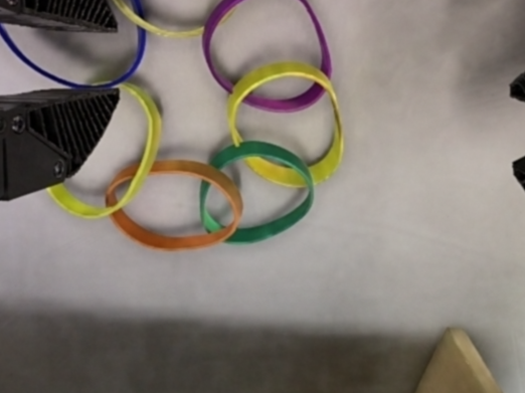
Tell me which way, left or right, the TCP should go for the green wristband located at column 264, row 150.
Looks like right.
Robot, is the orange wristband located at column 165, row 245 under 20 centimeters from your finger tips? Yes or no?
yes
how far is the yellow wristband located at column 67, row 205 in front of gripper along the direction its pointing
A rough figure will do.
5 centimeters along the approach axis.
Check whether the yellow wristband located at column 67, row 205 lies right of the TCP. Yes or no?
no
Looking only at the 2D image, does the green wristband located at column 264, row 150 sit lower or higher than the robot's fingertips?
In the 2D image, the green wristband located at column 264, row 150 appears lower than the robot's fingertips.
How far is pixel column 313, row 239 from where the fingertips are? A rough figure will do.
Distance is 18 centimeters.
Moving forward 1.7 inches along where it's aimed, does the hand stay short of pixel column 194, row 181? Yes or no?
yes
